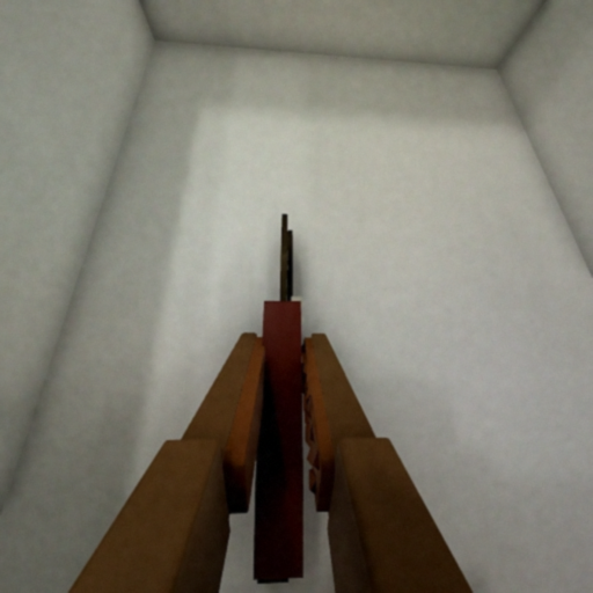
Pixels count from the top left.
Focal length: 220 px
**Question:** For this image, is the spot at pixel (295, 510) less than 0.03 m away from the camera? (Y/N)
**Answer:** N

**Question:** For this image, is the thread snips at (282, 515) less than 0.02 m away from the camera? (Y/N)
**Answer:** N

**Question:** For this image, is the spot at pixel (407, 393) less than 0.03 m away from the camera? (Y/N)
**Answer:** N

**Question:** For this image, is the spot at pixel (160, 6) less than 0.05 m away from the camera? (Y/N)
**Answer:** N

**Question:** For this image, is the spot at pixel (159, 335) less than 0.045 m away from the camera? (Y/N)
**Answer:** N

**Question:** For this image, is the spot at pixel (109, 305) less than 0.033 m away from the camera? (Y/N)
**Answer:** N

